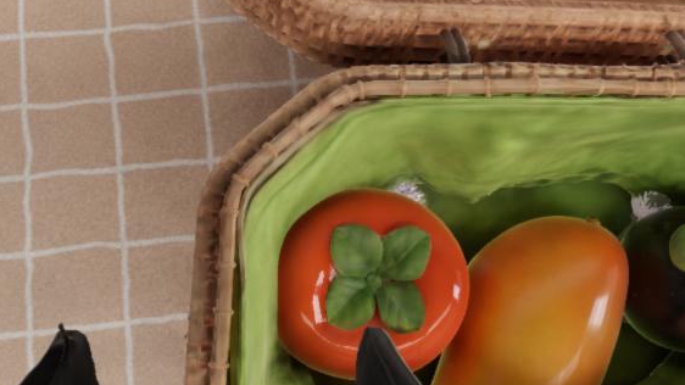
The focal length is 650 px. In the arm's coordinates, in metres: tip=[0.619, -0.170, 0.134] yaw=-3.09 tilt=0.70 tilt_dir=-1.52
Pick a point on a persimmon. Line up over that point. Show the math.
Persimmon: pixel (363, 245)
Where the gripper would land: (236, 330)
Offset right in the picture ≈ 0.051 m
Offset up in the picture ≈ 0.035 m
Picture right, in the arm's axes = (cos(yaw), sin(yaw)) = (cos(-3.09), sin(-3.09)) = (-0.999, -0.052)
Picture up, in the arm's axes = (-sin(yaw), cos(yaw)) = (0.052, -0.999)
Move = offset right × picture right + offset up × picture up = 0.051 × (-0.999, -0.052) + 0.035 × (0.052, -0.999) = (-0.049, -0.038) m
Goal = tip + move = (0.619, -0.170) + (-0.049, -0.038) = (0.570, -0.208) m
Length of the move = √((-0.049)² + (-0.038)²) = 0.062 m
Lined up before the move (within 0.02 m)? 0.062 ≥ 0.02, so no
